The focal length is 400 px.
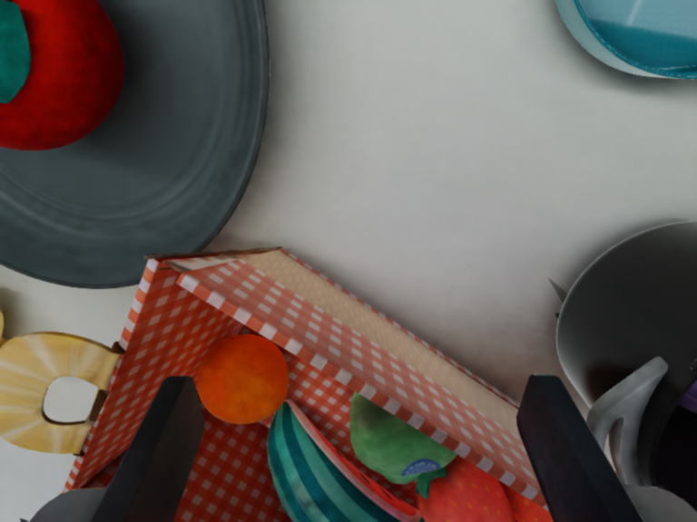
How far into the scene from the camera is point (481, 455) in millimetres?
151

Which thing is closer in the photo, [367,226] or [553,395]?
[553,395]

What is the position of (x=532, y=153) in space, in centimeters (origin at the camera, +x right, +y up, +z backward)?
(9.0, 5.3, -19.6)

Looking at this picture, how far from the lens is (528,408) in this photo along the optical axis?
0.338 feet

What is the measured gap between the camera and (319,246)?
0.777 feet

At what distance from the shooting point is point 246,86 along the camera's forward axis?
0.20m

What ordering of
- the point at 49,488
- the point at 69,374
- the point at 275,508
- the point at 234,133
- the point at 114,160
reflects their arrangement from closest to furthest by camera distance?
the point at 69,374 < the point at 234,133 < the point at 114,160 < the point at 275,508 < the point at 49,488

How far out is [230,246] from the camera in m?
0.25

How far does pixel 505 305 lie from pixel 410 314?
5.4cm

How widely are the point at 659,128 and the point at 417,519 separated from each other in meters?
0.27

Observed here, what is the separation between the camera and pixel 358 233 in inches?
9.01

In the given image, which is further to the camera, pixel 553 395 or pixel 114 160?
pixel 114 160

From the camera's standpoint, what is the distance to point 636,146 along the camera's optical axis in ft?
0.61

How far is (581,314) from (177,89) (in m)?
0.23

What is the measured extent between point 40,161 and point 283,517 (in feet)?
0.89

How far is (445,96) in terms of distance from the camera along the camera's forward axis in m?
0.19

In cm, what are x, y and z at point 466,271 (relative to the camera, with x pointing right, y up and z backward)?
(6.7, -0.6, -22.6)
